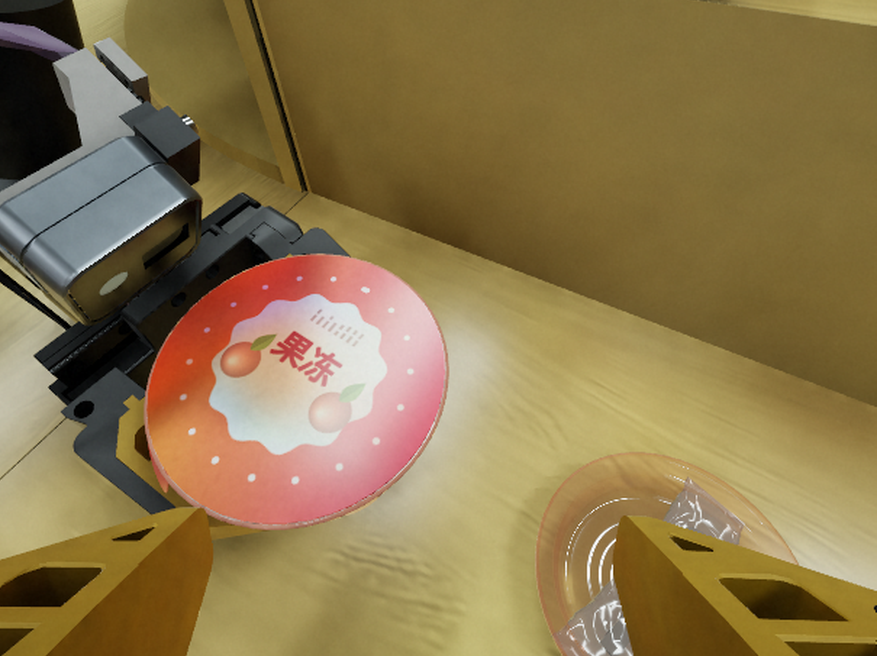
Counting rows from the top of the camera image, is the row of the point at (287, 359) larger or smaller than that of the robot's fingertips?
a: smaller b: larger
a
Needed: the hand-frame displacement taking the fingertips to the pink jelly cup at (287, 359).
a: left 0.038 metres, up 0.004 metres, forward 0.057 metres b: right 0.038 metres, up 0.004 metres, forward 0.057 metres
a
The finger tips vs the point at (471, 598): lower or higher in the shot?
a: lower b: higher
b
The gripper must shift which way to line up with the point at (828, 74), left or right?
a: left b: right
b
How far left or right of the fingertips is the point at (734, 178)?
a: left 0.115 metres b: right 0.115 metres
b
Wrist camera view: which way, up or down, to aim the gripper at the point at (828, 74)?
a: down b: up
b
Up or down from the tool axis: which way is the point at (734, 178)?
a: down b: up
b
